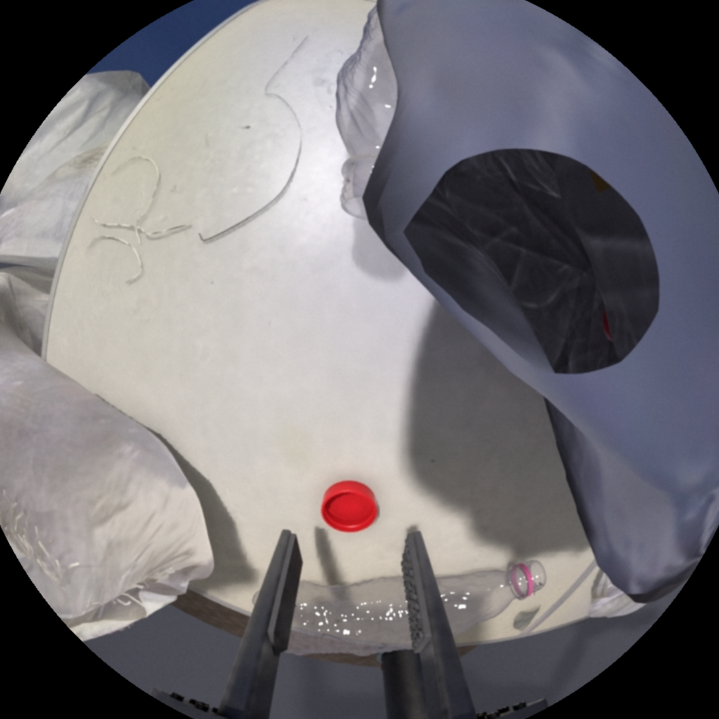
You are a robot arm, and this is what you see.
**Distance of the red plastic bottle cap seen at (338, 510) from camera < 6 centimetres? True or false?**
False.

**Distance from camera to the spot at pixel (559, 215): does it exceed 7.9 centimetres? True or false?**
True.

**Say whether the spot at pixel (541, 216) is located less than 7.4 centimetres from the camera that shot this. True or false?**
False.

**Depth reading at the spot at pixel (652, 282)? Give it in cm. Just the number.**
3.4

**From where the camera sits, does the spot at pixel (522, 216) lie nearer than the spot at pixel (144, 510)? True or false?**
False.

